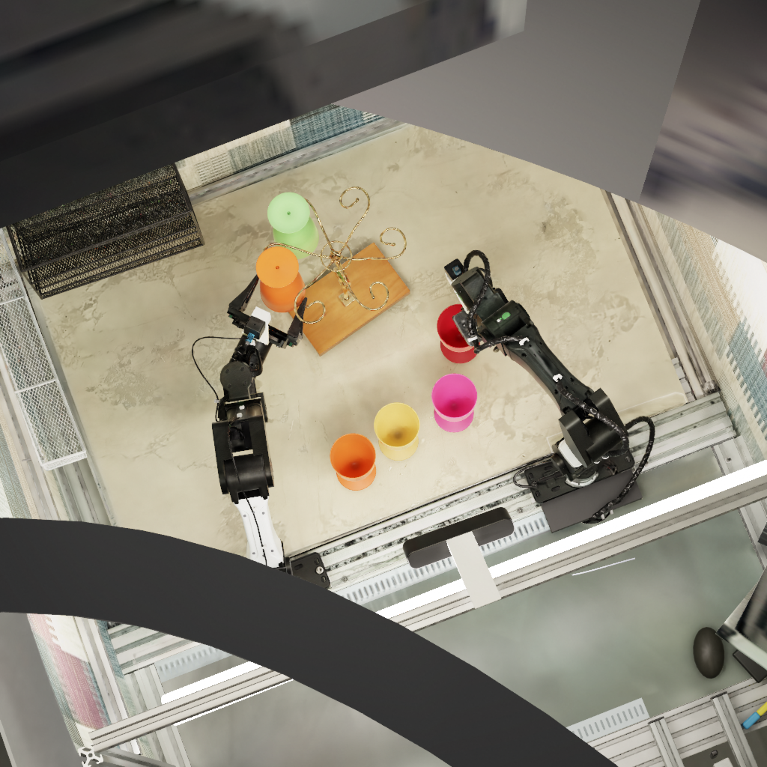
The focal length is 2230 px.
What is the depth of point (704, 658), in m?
4.073
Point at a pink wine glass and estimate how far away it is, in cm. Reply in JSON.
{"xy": [455, 415], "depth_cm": 412.6}
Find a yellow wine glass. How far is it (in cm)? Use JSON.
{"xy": [400, 424], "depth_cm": 412.6}
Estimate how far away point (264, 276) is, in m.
3.918
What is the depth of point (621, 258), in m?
4.258
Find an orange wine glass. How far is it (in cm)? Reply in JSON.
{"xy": [285, 281], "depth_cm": 391.5}
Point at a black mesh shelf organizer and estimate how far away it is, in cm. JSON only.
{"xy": [34, 264], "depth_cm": 411.5}
